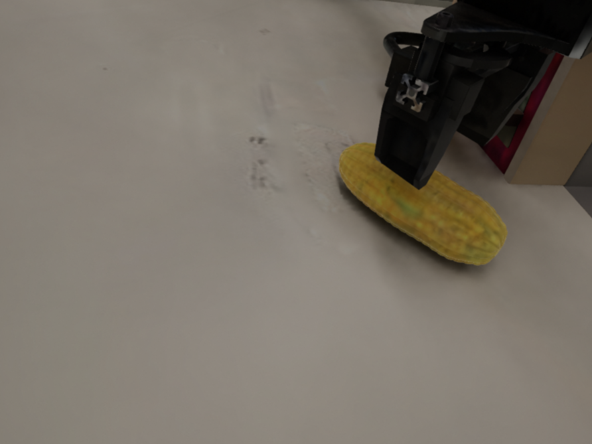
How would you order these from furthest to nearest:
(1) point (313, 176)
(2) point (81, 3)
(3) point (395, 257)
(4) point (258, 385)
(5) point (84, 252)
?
1. (2) point (81, 3)
2. (1) point (313, 176)
3. (3) point (395, 257)
4. (5) point (84, 252)
5. (4) point (258, 385)

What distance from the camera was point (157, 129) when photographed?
287 millimetres

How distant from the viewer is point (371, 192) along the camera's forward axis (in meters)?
0.245

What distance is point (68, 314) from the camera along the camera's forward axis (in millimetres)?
186

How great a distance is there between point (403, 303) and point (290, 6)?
1.189 feet

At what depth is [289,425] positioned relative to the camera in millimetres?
168

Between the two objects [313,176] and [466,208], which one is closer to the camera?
[466,208]

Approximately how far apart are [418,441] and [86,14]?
1.259 feet

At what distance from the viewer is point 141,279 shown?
204 mm

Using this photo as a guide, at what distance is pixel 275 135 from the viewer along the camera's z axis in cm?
30.3

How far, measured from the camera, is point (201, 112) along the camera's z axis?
0.310 meters

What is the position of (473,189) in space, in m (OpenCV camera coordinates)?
(0.105, -0.019, 0.295)

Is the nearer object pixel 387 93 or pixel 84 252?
pixel 387 93

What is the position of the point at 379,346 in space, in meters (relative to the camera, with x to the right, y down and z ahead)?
(0.033, 0.050, 0.198)

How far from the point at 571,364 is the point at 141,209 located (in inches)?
7.92

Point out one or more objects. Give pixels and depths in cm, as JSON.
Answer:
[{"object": "corn", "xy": [442, 227], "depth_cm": 22.6}]

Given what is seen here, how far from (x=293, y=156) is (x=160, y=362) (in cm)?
15.0

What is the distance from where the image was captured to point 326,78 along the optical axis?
0.375 metres
